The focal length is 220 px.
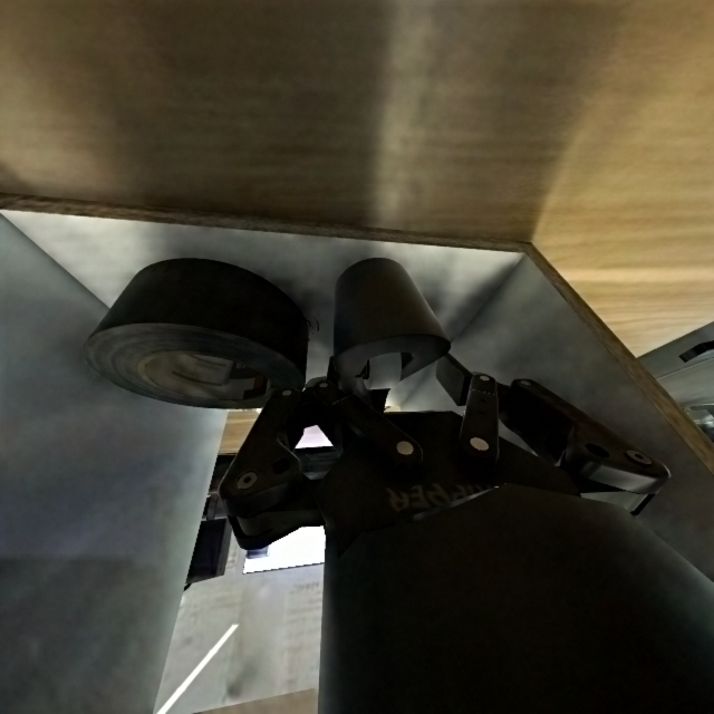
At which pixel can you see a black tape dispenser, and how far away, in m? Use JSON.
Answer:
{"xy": [367, 328], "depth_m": 0.096}

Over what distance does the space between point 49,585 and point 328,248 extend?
0.826ft

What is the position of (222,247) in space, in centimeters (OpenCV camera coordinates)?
(-7.8, -6.4, 12.5)

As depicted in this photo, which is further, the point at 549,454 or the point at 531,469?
the point at 549,454

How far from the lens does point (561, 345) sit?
12.2cm

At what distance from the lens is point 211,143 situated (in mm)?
100

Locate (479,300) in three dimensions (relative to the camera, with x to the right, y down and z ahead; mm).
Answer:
(101, -47, 178)

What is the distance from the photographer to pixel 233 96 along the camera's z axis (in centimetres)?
8.9

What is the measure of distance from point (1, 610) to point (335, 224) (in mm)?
261

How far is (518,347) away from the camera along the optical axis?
0.149m

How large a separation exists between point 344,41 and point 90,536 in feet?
0.987

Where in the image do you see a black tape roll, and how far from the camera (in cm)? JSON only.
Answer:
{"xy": [231, 353], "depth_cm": 12.5}

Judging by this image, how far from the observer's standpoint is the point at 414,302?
106 millimetres

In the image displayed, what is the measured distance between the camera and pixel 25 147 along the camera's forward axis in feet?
0.319

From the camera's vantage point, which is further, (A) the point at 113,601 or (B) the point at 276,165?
(A) the point at 113,601

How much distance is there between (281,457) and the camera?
7.3 centimetres

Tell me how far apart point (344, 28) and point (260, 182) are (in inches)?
2.54

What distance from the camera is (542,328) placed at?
13.2cm

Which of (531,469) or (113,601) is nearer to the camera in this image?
(531,469)
